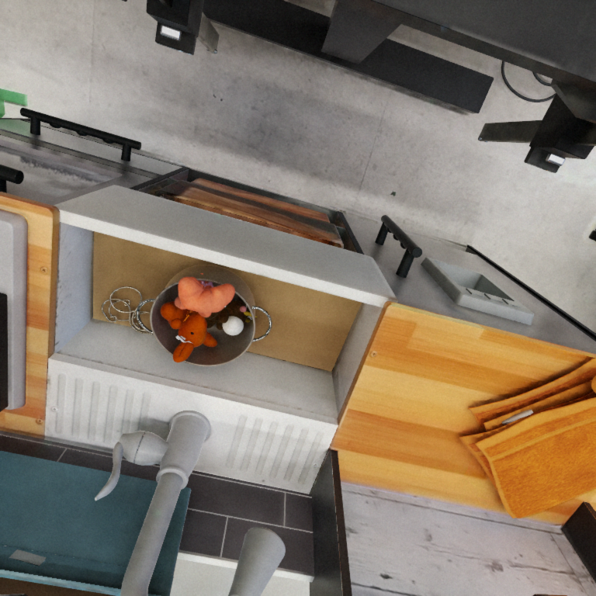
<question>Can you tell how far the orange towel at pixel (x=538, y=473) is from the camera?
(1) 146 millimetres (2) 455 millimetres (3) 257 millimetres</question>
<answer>2</answer>
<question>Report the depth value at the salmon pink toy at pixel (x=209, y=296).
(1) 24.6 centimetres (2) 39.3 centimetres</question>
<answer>2</answer>
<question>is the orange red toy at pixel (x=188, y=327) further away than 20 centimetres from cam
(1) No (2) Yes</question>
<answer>2</answer>
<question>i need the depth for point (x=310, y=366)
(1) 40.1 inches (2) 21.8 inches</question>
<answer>2</answer>
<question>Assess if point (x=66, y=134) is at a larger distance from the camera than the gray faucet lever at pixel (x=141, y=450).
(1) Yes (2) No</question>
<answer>1</answer>
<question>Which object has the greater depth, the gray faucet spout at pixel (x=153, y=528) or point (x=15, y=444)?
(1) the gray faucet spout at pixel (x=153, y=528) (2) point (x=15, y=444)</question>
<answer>2</answer>
